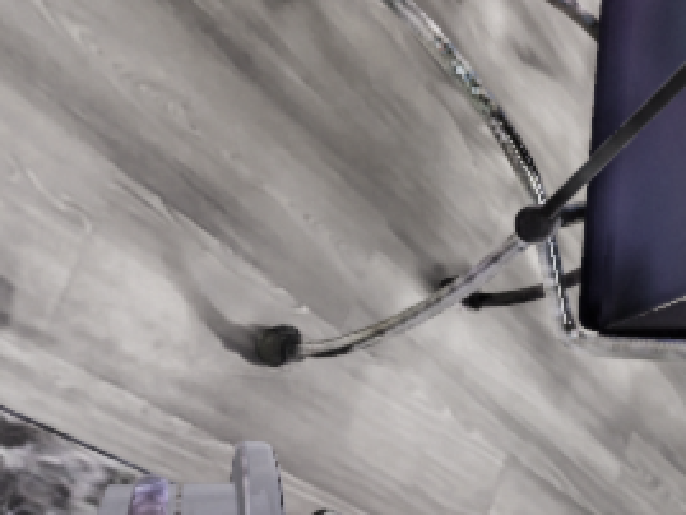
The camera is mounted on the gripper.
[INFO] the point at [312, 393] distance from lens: 1.77 m
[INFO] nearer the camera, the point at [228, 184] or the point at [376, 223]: the point at [228, 184]
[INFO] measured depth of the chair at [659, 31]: 1.36 m
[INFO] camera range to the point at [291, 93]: 1.63 m
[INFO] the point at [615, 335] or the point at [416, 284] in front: the point at [615, 335]
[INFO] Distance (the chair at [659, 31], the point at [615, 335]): 0.34 m
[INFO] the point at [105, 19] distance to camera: 1.34 m
